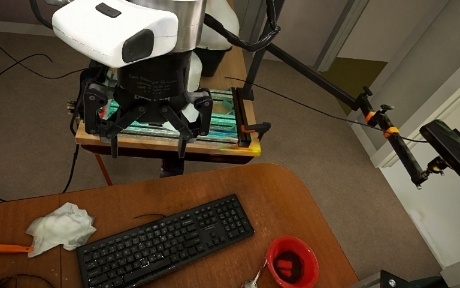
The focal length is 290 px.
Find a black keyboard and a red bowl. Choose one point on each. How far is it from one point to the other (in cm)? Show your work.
Black keyboard: at (104, 256), depth ≈ 70.1 cm
Red bowl: at (292, 261), depth ≈ 82.2 cm
Gap in the image plane ≈ 49.1 cm
Depth gap = 82.2 - 70.1 = 12.1 cm
Total distance = √(gap in the image plane² + depth gap²) = √(49.1² + 12.1²) = 50.6 cm
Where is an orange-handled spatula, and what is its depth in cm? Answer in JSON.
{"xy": [2, 246], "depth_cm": 67.1}
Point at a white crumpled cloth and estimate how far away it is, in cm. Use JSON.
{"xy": [67, 224], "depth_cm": 74.0}
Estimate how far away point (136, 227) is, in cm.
76.3
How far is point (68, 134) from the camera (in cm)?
184.3
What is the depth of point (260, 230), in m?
0.867
